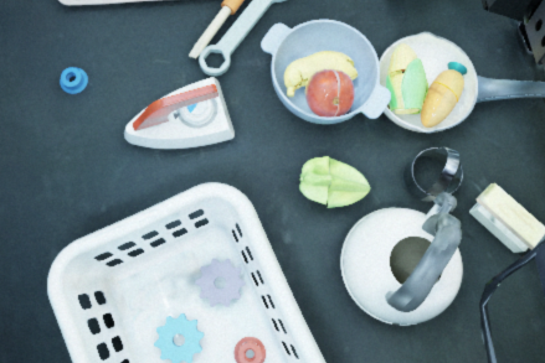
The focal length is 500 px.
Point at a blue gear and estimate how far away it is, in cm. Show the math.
Location: (169, 333)
Opposite edges: (159, 336), (199, 343)
Size in the image = √((199 - 159)² + (343 - 336)²) = 41 px
Real size ≈ 4.4 cm
Distance from the camera = focal length · real size / size in the image = 500 · 4.4 / 41 = 53.7 cm
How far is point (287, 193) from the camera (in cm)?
58.1
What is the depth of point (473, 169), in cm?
58.3
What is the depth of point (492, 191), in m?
0.542
